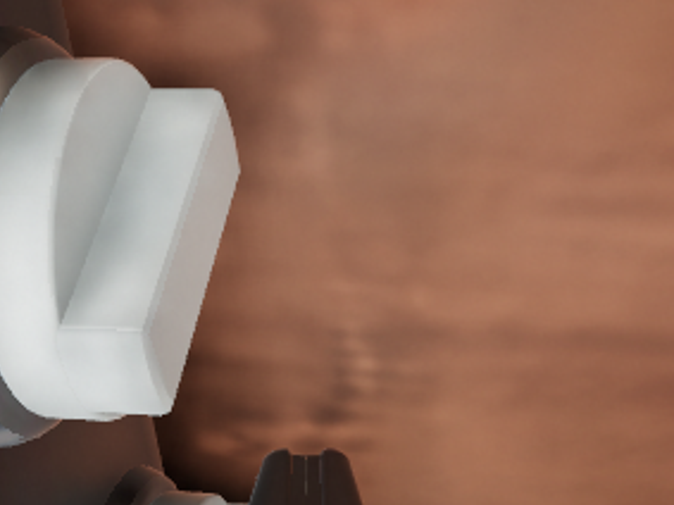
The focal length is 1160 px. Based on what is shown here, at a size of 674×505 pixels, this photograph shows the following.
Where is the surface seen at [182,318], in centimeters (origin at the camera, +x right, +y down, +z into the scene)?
(-1.1, 0.5, 8.3)

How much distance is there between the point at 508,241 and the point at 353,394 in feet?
0.081

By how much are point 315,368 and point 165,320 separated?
0.127 ft

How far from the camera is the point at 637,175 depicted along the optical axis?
0.321 feet

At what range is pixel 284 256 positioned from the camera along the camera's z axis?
0.109 meters

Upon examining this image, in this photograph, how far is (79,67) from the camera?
8.2cm

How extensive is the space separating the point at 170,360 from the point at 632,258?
0.145 ft

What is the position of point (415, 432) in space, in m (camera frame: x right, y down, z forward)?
(0.008, 0.019, 0.119)

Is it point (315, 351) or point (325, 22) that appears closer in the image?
point (325, 22)

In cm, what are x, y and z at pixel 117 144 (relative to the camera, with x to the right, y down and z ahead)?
(-1.6, -0.8, 8.6)

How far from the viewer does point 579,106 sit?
9.5 centimetres

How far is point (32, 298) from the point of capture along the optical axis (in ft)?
0.247

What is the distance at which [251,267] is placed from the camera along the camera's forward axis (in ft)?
0.361

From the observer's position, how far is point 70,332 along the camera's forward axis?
7.6 centimetres

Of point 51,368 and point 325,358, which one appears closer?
point 51,368

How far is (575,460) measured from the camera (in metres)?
0.118

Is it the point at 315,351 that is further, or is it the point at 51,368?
the point at 315,351

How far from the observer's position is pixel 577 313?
4.22 inches

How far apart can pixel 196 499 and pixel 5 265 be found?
47 millimetres

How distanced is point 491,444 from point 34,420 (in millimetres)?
51
